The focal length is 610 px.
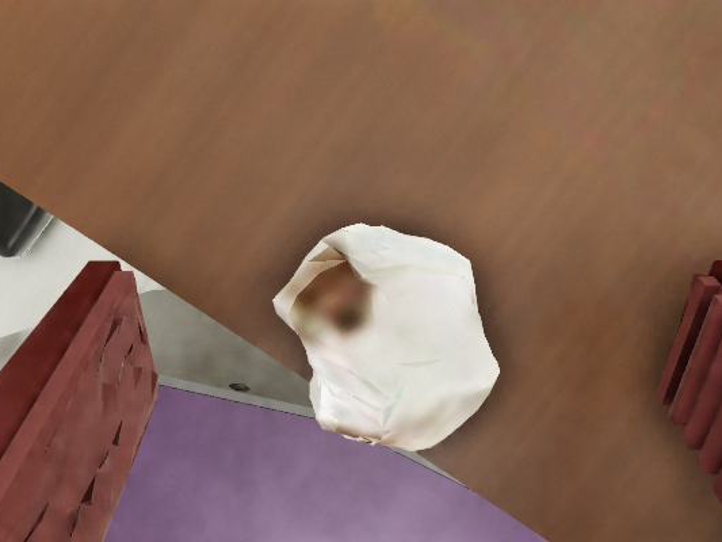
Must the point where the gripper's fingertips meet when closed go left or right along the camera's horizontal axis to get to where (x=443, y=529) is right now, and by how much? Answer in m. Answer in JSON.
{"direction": "right", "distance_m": 0.020}

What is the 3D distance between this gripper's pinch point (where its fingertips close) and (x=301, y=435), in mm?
123

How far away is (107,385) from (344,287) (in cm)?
2.9

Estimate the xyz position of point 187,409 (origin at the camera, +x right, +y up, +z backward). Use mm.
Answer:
(-55, -44, -193)

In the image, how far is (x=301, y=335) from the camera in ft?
0.245

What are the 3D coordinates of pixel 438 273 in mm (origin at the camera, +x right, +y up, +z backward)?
(9, 0, -74)

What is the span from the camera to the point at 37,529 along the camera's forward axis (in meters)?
0.052

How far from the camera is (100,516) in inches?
2.57

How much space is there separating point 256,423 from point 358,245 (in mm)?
130

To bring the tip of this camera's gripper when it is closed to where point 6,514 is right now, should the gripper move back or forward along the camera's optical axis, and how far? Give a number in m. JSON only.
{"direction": "back", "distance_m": 0.036}

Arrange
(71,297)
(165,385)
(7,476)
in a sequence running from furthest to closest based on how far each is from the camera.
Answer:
(165,385) → (71,297) → (7,476)

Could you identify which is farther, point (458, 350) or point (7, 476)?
point (458, 350)

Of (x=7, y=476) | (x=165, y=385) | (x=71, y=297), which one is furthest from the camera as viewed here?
(x=165, y=385)

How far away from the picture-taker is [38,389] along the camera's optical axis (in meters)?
0.057

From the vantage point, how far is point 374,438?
0.256 ft

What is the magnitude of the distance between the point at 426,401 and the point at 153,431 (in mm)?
144

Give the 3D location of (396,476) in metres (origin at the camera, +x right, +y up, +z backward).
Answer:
(0.011, -0.066, -0.197)

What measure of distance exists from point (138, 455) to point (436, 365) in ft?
0.498

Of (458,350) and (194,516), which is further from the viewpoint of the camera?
(194,516)

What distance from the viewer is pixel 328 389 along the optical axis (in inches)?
3.11

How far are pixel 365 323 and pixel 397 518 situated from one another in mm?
146

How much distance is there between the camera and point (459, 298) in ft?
0.245

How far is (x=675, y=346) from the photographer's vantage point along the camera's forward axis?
0.083 meters

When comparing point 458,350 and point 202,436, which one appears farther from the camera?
point 202,436

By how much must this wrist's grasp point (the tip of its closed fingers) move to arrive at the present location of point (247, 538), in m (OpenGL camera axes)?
(-0.044, -0.078, -0.114)

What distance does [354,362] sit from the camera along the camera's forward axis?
0.073m
